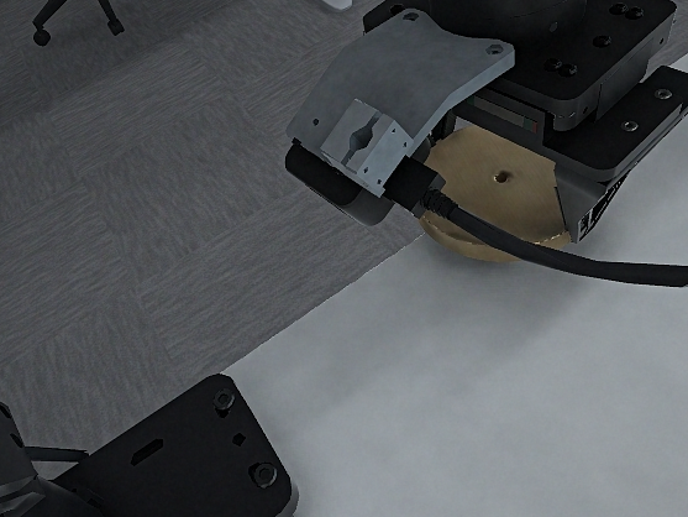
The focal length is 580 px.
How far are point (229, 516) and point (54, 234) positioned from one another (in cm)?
149.0

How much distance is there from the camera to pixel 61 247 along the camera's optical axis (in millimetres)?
1472

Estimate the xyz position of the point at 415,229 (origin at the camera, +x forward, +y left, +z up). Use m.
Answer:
(1.260, -0.154, 0.063)

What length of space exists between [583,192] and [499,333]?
84 mm

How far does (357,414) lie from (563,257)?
129 mm

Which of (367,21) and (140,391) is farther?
(140,391)

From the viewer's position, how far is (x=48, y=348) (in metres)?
1.276

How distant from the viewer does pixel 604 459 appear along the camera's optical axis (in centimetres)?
22.9

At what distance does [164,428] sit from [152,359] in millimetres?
1017

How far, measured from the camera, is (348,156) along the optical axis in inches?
6.95

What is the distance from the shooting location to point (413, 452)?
0.806ft

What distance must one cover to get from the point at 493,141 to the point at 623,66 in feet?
0.374

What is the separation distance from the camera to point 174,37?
2015 mm

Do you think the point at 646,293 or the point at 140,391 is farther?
the point at 140,391

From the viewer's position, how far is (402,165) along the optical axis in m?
0.205

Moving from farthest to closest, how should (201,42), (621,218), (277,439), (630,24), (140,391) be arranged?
1. (201,42)
2. (140,391)
3. (621,218)
4. (277,439)
5. (630,24)

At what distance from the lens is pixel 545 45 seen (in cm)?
20.9

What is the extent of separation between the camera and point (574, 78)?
196 mm

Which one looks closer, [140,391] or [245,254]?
[140,391]

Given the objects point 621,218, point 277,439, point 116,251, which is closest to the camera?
point 277,439

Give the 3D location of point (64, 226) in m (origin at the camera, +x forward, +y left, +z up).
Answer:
(1.520, 0.741, 0.083)

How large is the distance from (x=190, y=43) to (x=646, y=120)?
198.6 centimetres

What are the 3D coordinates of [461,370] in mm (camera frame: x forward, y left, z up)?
(264, -53, -51)
